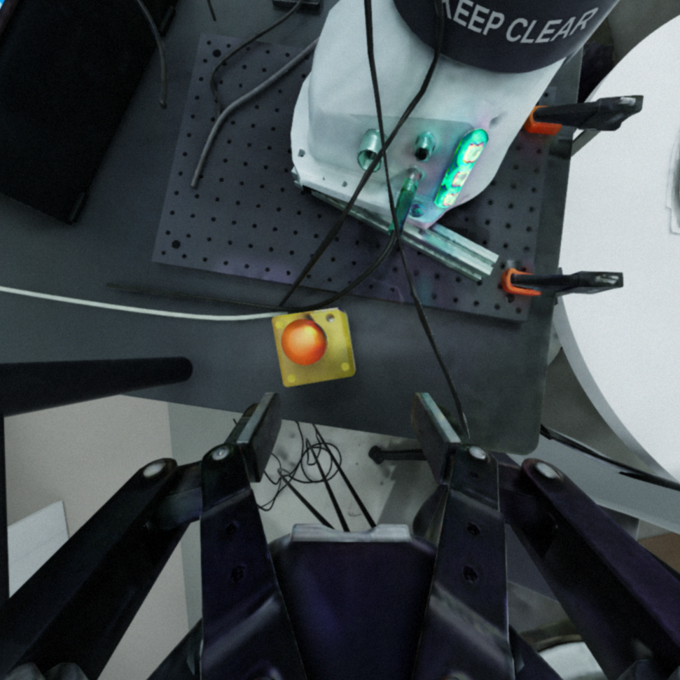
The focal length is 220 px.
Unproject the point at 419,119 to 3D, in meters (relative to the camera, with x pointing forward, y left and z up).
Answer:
(0.156, -0.057, 0.159)

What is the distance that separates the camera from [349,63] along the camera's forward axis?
0.15 meters

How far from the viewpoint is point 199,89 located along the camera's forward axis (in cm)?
27.6

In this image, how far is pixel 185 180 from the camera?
27.1 centimetres

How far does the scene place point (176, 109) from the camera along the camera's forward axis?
0.29 metres

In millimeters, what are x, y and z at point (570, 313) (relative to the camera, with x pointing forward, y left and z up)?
(327, -346, 41)

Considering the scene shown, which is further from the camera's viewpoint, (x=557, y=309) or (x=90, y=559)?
(x=557, y=309)

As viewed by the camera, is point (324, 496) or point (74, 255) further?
point (324, 496)

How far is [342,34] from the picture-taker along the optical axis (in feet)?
0.51

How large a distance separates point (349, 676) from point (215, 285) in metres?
0.31

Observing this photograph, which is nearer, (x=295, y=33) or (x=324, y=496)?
(x=295, y=33)

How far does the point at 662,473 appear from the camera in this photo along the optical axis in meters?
0.33

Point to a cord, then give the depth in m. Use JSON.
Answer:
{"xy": [265, 30], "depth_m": 0.271}

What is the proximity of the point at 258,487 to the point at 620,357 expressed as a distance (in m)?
1.26

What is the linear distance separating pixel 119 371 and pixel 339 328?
18.9cm

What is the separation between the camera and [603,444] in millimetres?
1032

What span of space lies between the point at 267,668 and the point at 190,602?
1655 millimetres

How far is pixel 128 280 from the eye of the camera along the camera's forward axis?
279 millimetres

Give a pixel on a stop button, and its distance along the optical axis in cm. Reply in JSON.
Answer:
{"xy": [321, 334], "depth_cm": 18.5}
